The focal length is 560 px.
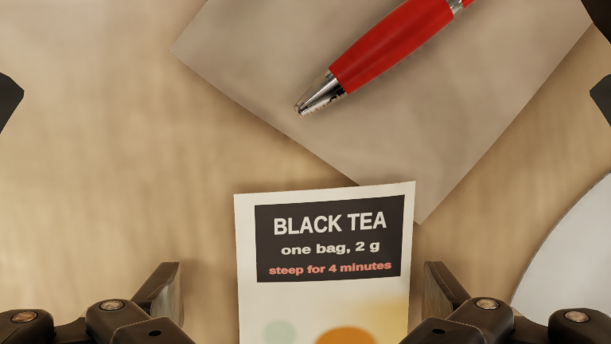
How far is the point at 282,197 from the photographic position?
178 millimetres

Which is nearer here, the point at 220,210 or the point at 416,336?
the point at 416,336

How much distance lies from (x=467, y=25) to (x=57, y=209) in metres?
0.14

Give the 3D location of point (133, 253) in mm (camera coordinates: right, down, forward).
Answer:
(-57, 27, 186)

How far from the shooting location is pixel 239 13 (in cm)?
17.0

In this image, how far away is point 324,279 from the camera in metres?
0.18

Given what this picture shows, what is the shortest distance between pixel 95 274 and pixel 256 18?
0.10m

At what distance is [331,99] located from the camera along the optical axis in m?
0.16

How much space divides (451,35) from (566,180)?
0.198ft

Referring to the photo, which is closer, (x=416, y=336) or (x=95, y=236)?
(x=416, y=336)

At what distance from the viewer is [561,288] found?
0.18m

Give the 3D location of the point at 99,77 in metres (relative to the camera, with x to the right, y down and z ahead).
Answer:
(-0.065, -0.030, 0.176)

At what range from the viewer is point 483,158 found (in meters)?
0.18

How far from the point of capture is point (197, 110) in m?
0.18

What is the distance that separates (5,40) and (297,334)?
132 millimetres

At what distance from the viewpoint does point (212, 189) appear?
182 mm
